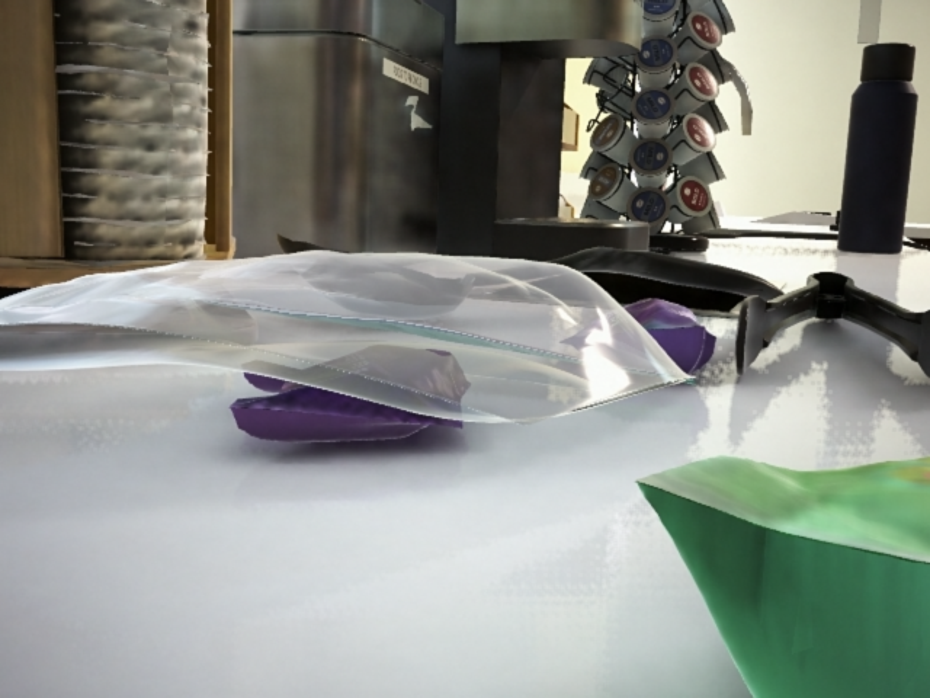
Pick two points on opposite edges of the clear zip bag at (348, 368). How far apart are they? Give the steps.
Real size ≈ 4.6 cm
Endpoints: (348, 253), (348, 440)
Apparent size = 440 - 253 = 187 px
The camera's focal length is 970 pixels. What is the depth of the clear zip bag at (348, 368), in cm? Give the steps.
Distance = focal length × real size / apparent size = 970 × 4.6 / 187 = 23.9 cm
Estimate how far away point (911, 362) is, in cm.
40.2
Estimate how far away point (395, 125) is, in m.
0.767
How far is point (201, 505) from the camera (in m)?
0.193
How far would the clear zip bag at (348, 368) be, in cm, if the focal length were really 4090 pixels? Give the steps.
Distance = focal length × real size / apparent size = 4090 × 4.6 / 187 = 100.6 cm
